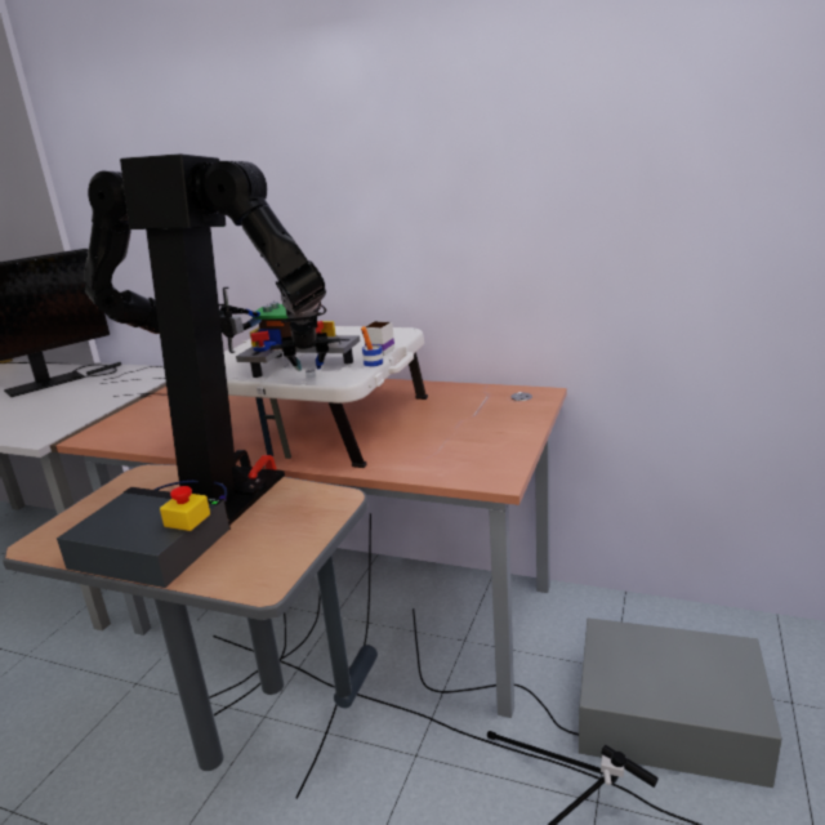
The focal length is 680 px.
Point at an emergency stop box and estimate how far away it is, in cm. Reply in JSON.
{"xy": [188, 517], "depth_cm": 130.1}
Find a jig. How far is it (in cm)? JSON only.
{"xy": [257, 357], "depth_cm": 171.1}
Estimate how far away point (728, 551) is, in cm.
214.3
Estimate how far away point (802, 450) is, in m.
1.949
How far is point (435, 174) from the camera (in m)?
2.013
